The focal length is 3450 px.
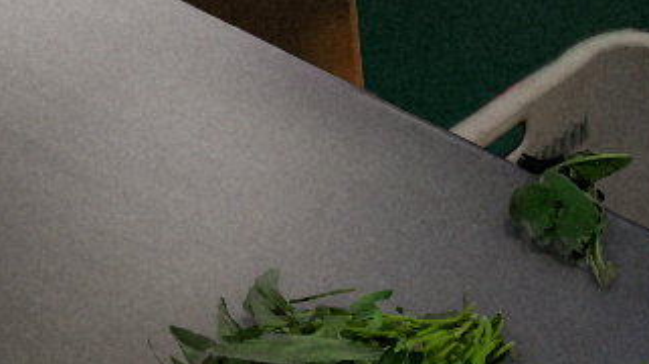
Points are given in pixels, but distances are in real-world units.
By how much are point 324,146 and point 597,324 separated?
304 mm

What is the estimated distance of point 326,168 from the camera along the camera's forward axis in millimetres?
2843

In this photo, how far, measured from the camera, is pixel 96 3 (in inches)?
118.53

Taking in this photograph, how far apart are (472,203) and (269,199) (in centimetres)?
16.5

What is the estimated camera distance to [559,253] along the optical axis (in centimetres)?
276.3

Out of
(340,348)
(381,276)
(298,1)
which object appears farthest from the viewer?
(298,1)

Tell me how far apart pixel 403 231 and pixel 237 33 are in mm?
292

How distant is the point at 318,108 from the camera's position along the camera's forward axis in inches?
114.24

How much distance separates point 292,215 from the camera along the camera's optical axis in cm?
279.9

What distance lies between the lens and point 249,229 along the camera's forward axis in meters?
2.787

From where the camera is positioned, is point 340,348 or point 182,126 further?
point 182,126

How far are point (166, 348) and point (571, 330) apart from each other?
1.037 feet

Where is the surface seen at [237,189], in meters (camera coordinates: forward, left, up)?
(2.824, 0.071, -0.006)

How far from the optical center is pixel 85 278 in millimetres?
2744

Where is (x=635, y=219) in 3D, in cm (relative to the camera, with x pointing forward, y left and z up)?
(344.0, -31.1, -3.7)

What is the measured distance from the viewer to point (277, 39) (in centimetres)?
323.5

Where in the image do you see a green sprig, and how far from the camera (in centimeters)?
(581,172), 283.3 centimeters

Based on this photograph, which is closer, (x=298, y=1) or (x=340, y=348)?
(x=340, y=348)
